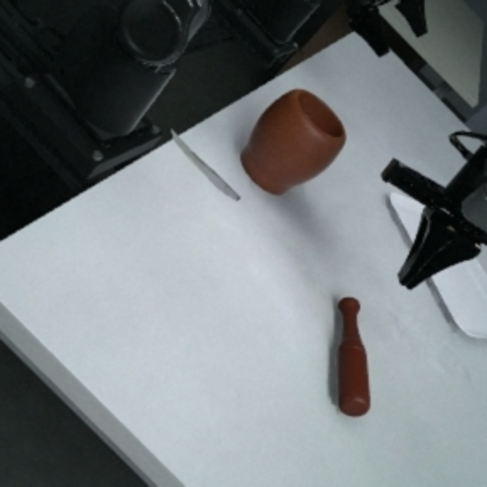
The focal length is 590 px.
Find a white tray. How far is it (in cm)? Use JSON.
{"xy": [479, 296], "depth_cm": 93.7}
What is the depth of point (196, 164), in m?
0.68
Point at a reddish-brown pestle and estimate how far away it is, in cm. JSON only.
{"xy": [355, 381], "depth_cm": 57.1}
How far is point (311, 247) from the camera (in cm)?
72.8
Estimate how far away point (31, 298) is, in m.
0.44
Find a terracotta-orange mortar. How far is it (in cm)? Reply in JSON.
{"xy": [313, 139], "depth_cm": 67.4}
